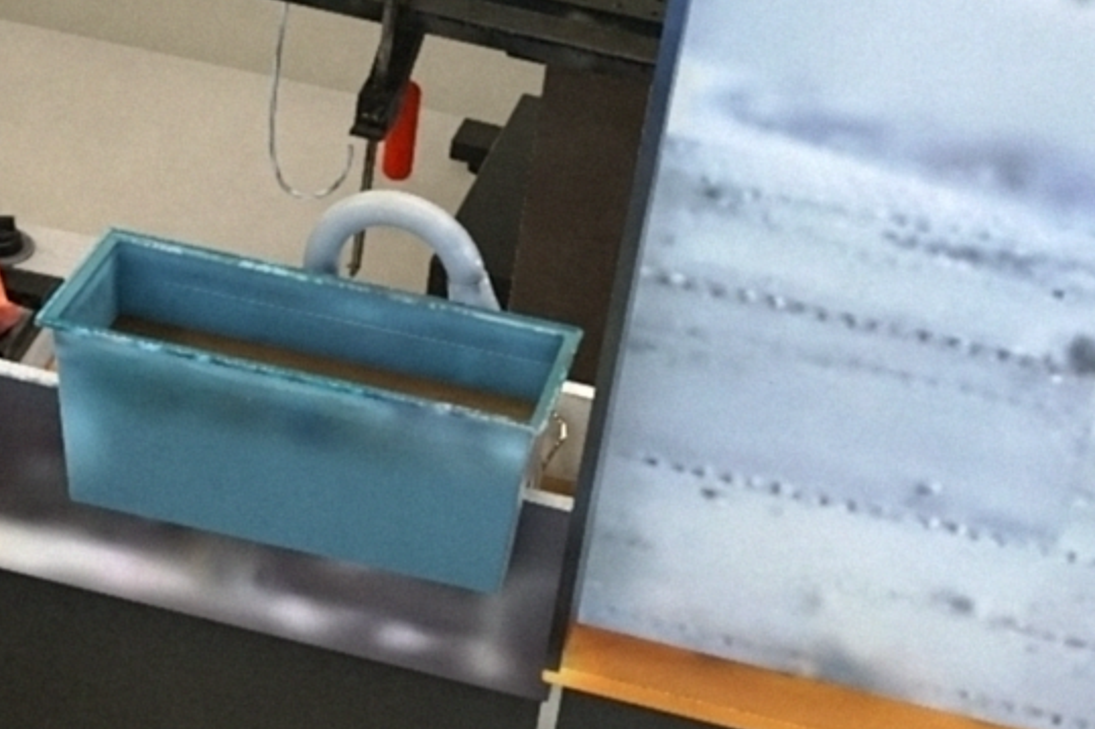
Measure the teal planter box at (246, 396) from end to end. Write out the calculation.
Actual size ≈ 25.0 cm
Edges: (54, 354), (538, 461)
Size in the image = √((538 - 54)² + (461 - 354)²) = 496 px
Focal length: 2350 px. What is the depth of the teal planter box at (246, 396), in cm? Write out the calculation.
Depth = focal length × actual size / size in the image = 2350 × 25.0 / 496 = 118.4 cm
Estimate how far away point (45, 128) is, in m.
2.820
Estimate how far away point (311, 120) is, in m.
2.952
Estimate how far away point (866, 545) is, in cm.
124.4
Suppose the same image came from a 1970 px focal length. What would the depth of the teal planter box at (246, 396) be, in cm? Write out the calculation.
Depth = focal length × actual size / size in the image = 1970 × 25.0 / 496 = 99.3 cm
